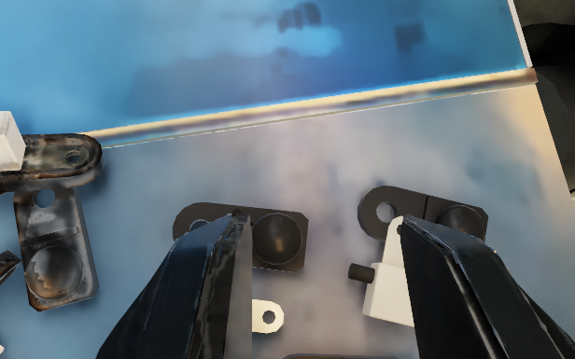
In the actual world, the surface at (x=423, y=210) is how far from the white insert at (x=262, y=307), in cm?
approx. 6.3 cm

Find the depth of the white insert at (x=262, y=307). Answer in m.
approx. 0.145 m

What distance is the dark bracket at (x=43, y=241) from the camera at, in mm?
approx. 142 mm

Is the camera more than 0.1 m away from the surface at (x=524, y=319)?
no

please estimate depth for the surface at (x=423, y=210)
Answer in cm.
approx. 15.7 cm

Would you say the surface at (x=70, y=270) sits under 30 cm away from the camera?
yes

